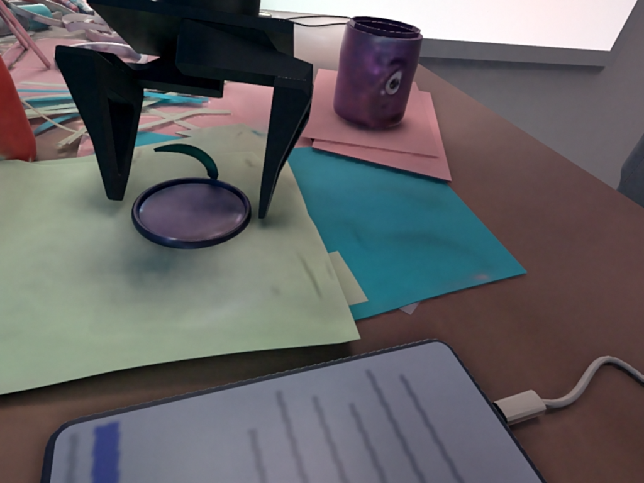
Let me know the depth of the purple small pot located at (381, 43). Measure in inches.
13.2
dist the paper fan located at (10, 21) to the spot at pixel (97, 35), in inches?
4.7
Check: the paper fan located at (10, 21) nearer than 22 inches to camera? Write 1 for yes and 0 for no.
1
I'd like to know the distance between the purple small pot located at (381, 43) and the spot at pixel (510, 482). Measure in inches.
12.4
Kindly provide the distance between the spot at pixel (627, 57) and the spot at pixel (58, 385). Measure in inches.
61.2
